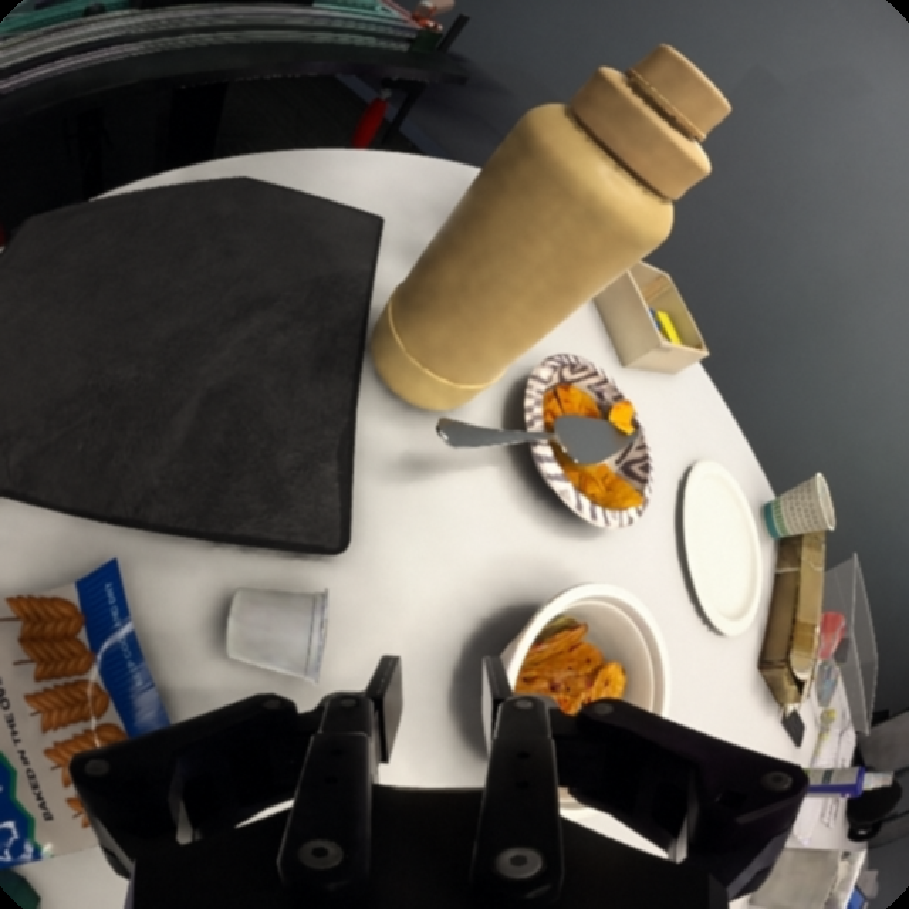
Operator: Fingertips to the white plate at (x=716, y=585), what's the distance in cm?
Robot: 43.1 centimeters
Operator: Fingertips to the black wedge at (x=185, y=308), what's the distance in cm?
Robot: 26.5 centimeters
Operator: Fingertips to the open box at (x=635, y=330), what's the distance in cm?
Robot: 42.8 centimeters
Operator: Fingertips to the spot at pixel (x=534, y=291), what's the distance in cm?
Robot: 17.1 centimeters
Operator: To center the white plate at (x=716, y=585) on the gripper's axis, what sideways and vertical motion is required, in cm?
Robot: right 31.1 centimeters / down 4.7 centimeters
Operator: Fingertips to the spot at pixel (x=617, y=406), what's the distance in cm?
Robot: 29.8 centimeters
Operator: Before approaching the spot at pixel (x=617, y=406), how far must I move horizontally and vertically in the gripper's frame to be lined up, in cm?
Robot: right 14.9 centimeters / up 14.2 centimeters
